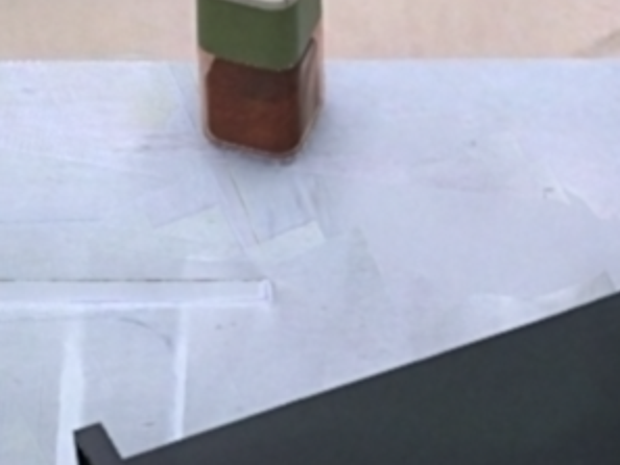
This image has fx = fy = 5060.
Tell me the distance from the viewpoint to the green container located at (261, 21). -> 2.72 m
If I'm looking through this camera, how far away is the point at (259, 436)? -> 2.47 m
What distance separates the point at (593, 105) from the camera? -> 2.83 m
what is distance between the green container located at (261, 21) and the point at (489, 372) -> 0.31 m
how far the point at (86, 445) from the point at (236, 324) -> 0.31 m
Can you tell how far the point at (303, 222) is from the camera? -> 2.77 m
